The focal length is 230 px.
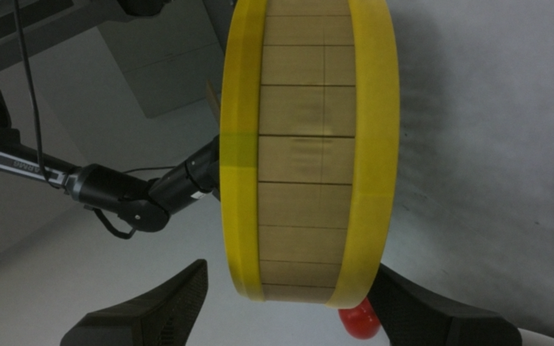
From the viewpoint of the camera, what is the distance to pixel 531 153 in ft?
0.384

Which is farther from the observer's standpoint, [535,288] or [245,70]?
[535,288]

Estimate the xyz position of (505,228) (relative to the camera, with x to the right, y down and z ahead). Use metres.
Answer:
(0.145, 0.035, 0.145)

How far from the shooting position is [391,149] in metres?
0.081

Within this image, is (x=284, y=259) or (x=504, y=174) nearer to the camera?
(x=284, y=259)

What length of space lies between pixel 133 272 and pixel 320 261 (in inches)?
44.14

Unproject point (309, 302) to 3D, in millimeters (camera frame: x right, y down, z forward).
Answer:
(19, 76, 135)

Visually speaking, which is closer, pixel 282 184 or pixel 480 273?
pixel 282 184

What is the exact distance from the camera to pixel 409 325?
9.9 centimetres

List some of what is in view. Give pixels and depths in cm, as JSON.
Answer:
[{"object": "bamboo steamer", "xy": [316, 171], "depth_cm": 8.5}]

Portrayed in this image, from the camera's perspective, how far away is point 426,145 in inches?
6.82

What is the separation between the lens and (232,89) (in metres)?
0.087

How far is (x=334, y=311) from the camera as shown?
49.0 centimetres

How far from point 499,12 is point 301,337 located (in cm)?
54.6

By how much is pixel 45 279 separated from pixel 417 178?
1800 mm

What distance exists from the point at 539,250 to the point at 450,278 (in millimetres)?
94

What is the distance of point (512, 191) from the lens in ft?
0.436

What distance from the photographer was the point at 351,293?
0.351ft
